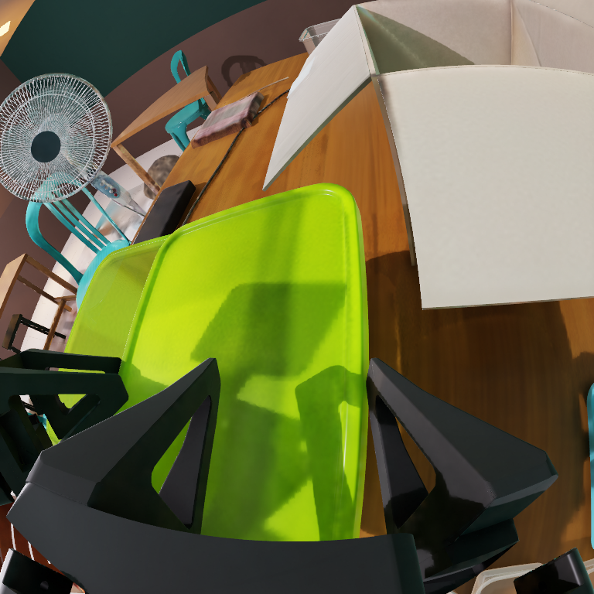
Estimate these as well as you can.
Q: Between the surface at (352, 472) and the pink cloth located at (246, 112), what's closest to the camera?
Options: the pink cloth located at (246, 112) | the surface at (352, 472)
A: the surface at (352, 472)
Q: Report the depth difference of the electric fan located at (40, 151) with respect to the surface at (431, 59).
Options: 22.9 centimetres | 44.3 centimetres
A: 22.9 centimetres
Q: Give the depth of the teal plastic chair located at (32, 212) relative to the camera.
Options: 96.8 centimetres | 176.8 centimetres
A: 96.8 centimetres
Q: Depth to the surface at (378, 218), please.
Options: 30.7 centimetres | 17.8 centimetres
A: 30.7 centimetres
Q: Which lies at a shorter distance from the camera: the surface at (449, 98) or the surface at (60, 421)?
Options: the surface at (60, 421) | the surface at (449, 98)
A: the surface at (449, 98)
